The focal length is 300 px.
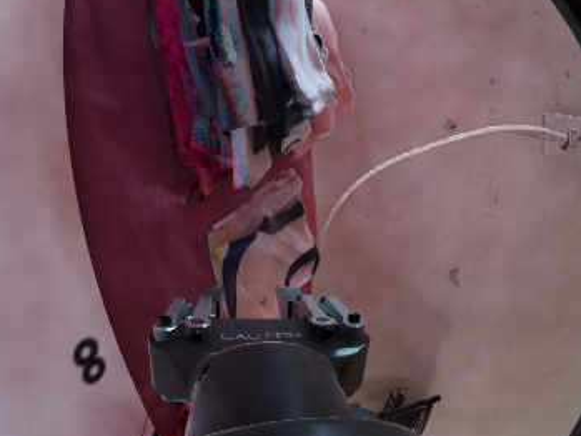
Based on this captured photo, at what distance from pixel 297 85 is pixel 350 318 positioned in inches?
5.58

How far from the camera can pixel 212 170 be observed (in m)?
0.209

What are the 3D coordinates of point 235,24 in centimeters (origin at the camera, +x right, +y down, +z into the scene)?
(-2.8, -11.0, 14.2)

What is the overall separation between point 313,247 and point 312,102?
0.295 metres

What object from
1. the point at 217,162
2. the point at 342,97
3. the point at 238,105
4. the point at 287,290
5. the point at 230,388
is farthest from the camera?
the point at 342,97

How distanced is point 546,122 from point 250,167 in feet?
1.830

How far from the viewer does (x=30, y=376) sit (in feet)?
0.277

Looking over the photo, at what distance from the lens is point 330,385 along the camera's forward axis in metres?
0.070

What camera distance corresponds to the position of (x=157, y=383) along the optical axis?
0.098 meters

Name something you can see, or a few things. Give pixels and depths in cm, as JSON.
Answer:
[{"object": "wall socket", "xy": [576, 140], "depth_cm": 36.8}, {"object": "folded white garment", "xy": [285, 0], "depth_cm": 16.3}]

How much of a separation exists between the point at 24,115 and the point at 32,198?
38 millimetres

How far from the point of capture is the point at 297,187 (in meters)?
0.408

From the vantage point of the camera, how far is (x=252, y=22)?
15.3 centimetres

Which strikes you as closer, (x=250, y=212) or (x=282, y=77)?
(x=282, y=77)

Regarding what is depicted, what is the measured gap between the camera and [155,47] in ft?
0.541

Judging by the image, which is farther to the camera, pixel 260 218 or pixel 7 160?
pixel 260 218

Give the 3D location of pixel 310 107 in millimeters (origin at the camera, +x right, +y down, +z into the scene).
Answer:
(14, -73, 187)

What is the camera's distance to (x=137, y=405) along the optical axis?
0.149 metres
